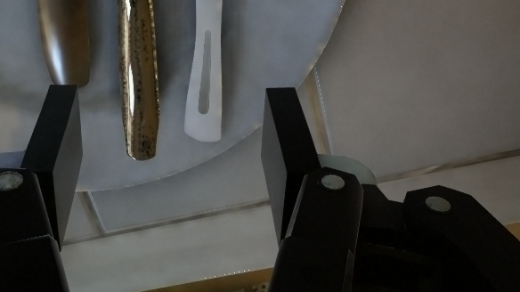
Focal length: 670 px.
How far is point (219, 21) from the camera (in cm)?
24.0
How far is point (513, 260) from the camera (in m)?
0.110
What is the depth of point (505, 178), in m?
0.298
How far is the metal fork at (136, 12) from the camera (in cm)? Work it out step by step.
True size ≈ 1.3 cm
Endpoints: (117, 14), (153, 12)
Apparent size = sqrt((153 - 117)^2 + (14 - 12)^2) = 36 px
Depth = focal length * true size / apparent size = 670 * 1.3 / 36 = 24.2 cm
